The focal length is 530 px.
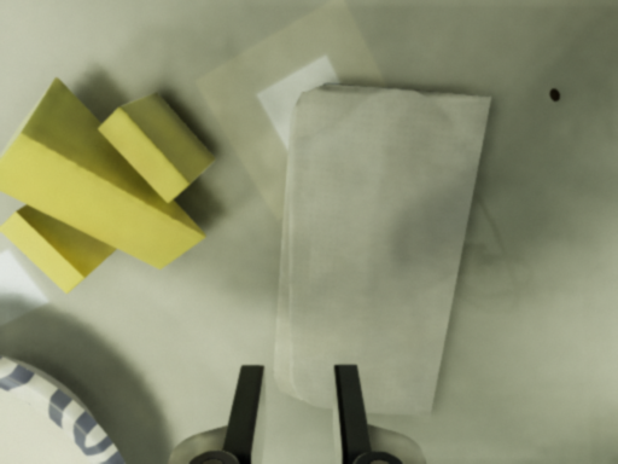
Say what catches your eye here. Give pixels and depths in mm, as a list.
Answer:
- white napkin [357, 247]: 189 mm
- stacked yellow blocks [164, 138]: 163 mm

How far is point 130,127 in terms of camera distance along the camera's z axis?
0.504ft

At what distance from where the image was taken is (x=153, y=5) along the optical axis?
0.170 meters

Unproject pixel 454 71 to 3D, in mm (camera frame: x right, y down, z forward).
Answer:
(46, -51, 169)

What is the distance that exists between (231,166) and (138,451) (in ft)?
0.465

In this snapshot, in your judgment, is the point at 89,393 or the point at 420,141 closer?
the point at 420,141

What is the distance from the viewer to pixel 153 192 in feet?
0.542

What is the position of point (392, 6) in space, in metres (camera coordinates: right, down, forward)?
(0.026, -0.070, 0.164)

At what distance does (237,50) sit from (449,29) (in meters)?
0.068

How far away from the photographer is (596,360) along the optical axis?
0.201 meters

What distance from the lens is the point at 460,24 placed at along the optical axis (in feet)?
0.538

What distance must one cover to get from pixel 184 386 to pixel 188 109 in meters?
0.116

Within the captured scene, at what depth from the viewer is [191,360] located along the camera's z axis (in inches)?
8.60

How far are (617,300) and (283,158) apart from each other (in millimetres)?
131

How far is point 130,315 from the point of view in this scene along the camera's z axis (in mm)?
213

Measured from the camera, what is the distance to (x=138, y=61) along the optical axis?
177mm

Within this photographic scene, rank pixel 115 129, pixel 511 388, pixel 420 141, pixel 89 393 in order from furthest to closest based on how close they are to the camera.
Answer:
1. pixel 89 393
2. pixel 511 388
3. pixel 420 141
4. pixel 115 129

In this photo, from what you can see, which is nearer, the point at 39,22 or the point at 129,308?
the point at 39,22
